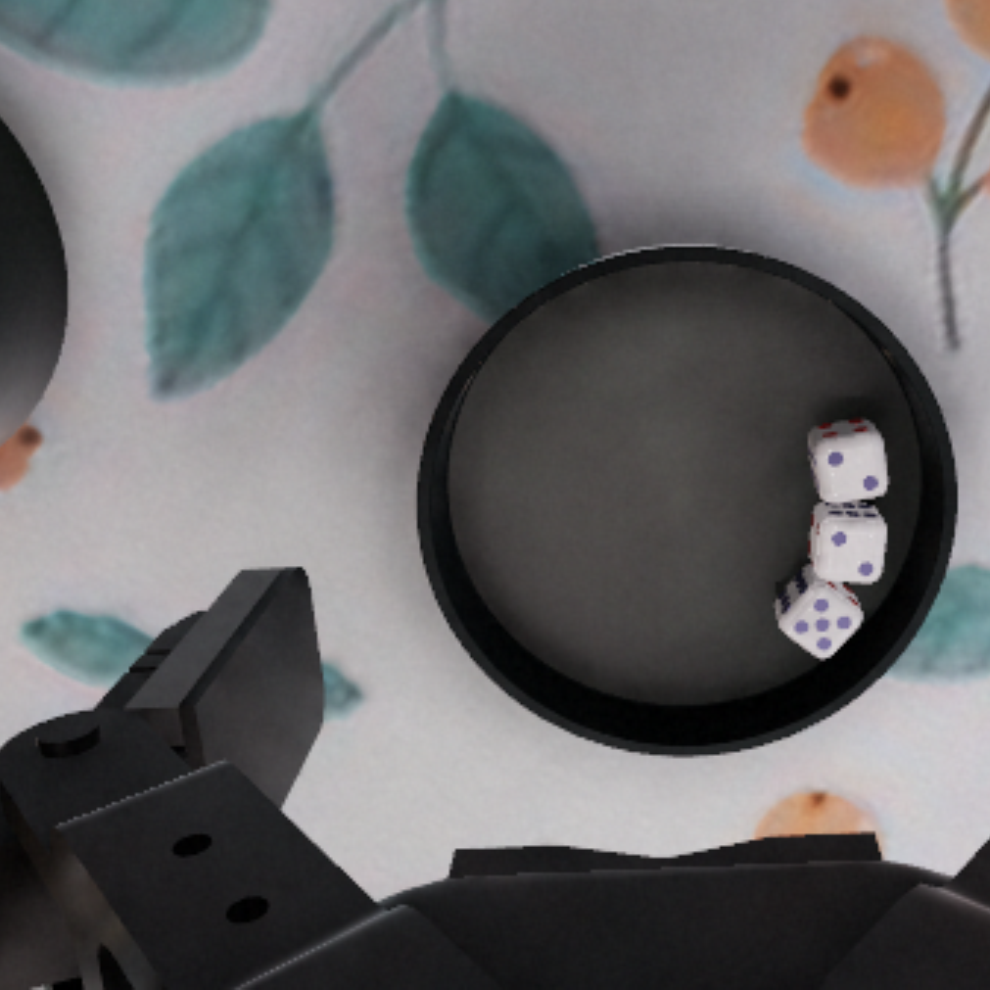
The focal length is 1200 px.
measured depth of the white die located at <812, 606>: 19 centimetres
camera depth of the die located at <832, 468>: 18 centimetres
the die located at <832, 468> width (real): 1 centimetre
